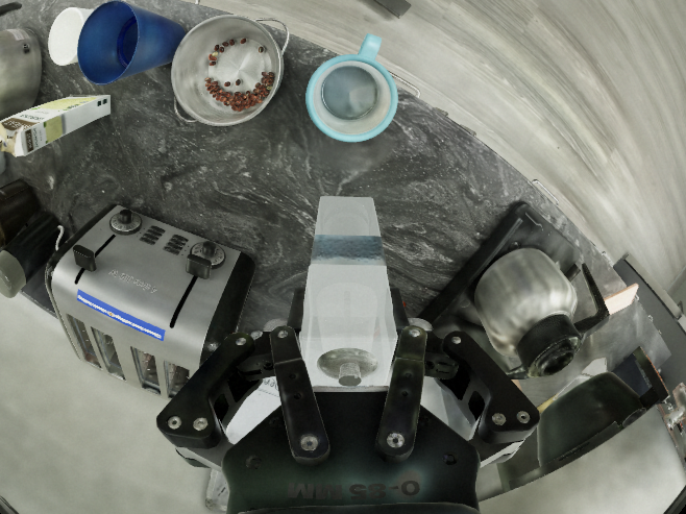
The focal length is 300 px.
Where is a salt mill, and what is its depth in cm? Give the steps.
Pixel: (340, 272)
Endpoints: (305, 290), (389, 290)
Size in pixels = 389 − 305 = 84 px
Real size ≈ 4.5 cm
Distance = focal length × real size ÷ size in pixels = 300 × 4.5 ÷ 84 = 16.1 cm
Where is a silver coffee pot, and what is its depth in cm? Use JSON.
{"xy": [514, 285], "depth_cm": 37.4}
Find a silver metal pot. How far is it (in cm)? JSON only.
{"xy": [196, 70], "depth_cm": 27.5}
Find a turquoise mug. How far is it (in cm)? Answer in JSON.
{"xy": [339, 108], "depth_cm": 31.1}
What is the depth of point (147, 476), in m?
0.322
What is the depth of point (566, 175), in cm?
121.0
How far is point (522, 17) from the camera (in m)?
0.795
